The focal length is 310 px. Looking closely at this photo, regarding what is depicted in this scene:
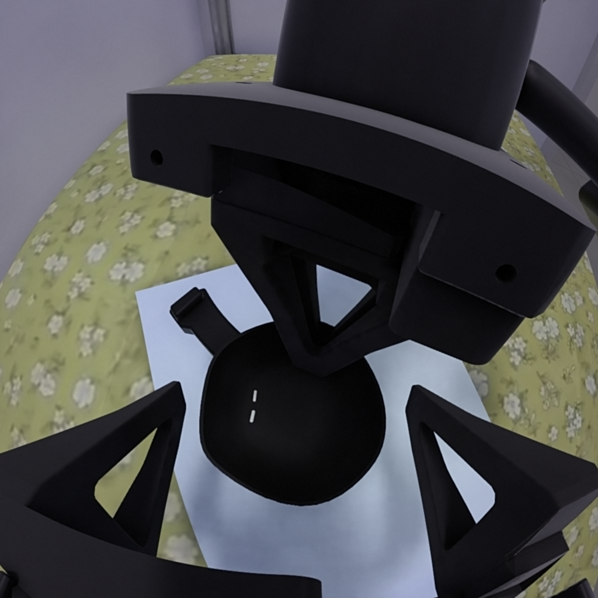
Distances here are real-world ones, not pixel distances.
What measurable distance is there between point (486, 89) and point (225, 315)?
19.7 cm

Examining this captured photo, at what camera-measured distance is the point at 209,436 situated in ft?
0.340

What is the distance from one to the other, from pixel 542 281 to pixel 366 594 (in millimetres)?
208

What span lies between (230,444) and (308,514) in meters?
0.087

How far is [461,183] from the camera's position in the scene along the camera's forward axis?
0.079ft

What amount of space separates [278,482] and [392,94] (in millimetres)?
120

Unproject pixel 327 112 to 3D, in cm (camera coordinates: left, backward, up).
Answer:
(-0.3, -2.7, 1.9)

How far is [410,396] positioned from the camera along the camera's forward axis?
10.9 cm

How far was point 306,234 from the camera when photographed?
63 mm

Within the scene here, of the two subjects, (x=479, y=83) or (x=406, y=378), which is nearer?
(x=479, y=83)

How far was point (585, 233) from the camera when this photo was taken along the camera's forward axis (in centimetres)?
2.1

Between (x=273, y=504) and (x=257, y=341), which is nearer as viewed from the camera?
(x=257, y=341)

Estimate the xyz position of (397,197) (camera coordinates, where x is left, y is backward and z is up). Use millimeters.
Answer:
(-28, -81, 29)

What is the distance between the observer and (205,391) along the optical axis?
0.109m

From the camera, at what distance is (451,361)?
19.5cm

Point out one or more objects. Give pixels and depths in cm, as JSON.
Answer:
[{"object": "black rounded container", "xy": [245, 430], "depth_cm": 11.6}]

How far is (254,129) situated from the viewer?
0.029 m

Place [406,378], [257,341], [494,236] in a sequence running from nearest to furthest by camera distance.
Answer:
[494,236]
[257,341]
[406,378]
